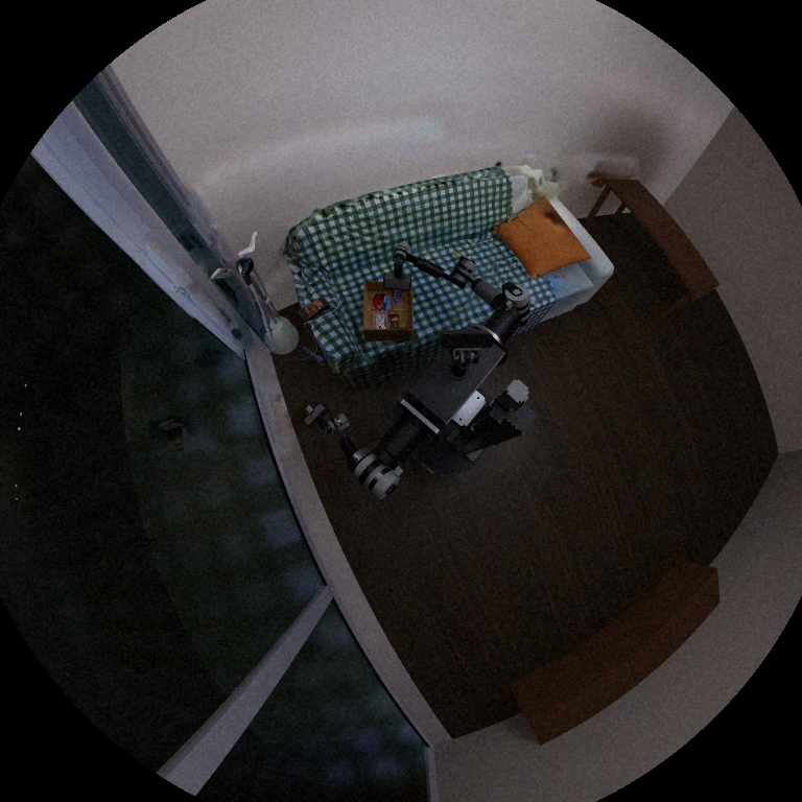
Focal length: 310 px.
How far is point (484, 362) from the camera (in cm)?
100.4
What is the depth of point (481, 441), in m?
1.311
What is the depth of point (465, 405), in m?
1.226
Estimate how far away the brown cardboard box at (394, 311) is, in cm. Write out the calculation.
Actual size: about 28.3 cm
Edges: (363, 311), (413, 311)
Apparent size = 413 - 363 = 50 px
Depth = focal length * actual size / apparent size = 310 * 28.3 / 50 = 175.5 cm
